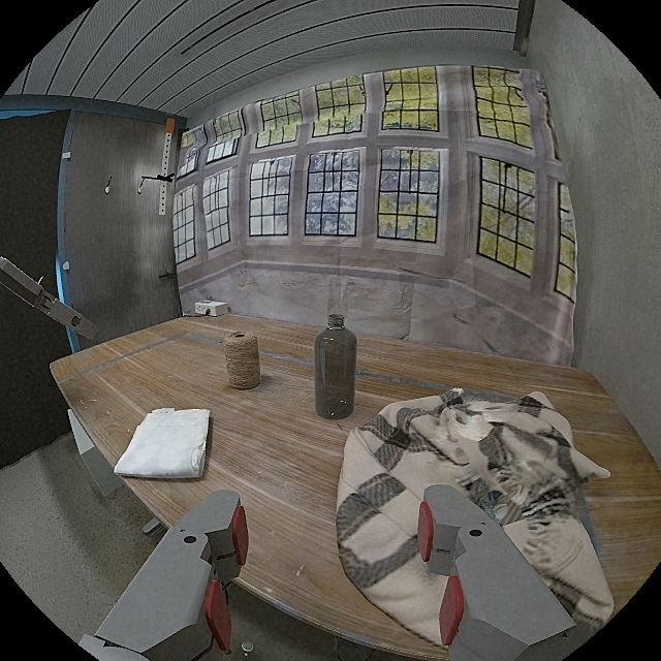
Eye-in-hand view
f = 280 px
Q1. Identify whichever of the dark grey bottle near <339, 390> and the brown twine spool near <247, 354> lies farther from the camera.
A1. the brown twine spool

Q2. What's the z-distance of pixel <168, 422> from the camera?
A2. 0.379 m

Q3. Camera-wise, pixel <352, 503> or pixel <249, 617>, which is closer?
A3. pixel <352, 503>

